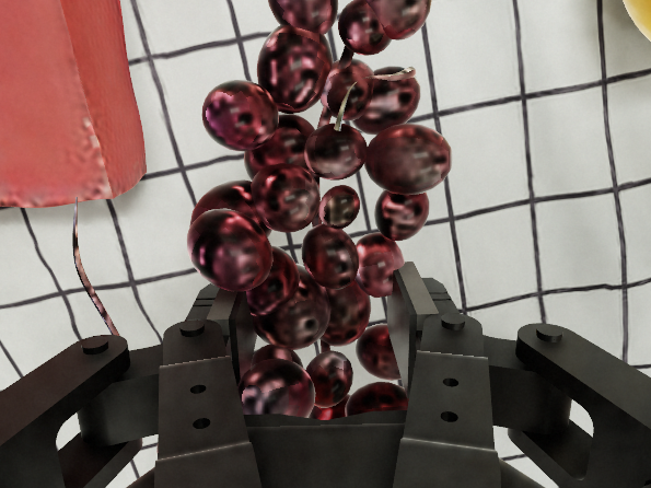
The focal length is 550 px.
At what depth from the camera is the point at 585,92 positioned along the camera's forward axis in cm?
23.9

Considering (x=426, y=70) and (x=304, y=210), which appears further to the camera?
(x=426, y=70)

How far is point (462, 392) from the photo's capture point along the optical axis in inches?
3.33

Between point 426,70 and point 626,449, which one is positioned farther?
point 426,70

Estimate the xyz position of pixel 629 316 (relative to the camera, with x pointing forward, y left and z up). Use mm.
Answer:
(270, -149, -36)

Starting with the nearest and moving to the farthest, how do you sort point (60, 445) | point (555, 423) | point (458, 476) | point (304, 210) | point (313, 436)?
point (458, 476)
point (313, 436)
point (555, 423)
point (304, 210)
point (60, 445)

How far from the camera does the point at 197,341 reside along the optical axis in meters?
0.11

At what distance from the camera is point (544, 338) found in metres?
0.11

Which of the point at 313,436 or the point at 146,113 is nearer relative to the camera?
the point at 313,436

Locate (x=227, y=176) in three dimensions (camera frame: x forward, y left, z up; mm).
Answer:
(252, 45, 31)

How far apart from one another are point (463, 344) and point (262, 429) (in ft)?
0.14

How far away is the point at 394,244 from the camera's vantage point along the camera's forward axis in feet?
0.50

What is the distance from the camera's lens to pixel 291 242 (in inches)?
10.37

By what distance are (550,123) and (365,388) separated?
6.13 inches

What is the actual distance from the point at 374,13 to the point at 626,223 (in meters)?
0.19

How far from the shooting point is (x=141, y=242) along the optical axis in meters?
0.26

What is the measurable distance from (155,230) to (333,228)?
0.14 m

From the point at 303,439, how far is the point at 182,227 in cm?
18.9

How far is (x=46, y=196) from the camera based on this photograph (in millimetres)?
204

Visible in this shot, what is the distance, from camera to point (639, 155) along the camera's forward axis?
25.1cm

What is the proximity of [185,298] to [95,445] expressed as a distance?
158 mm

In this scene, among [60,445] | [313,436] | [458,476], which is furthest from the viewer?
[60,445]

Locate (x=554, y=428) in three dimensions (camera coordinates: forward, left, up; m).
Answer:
(0.111, -0.046, -0.037)
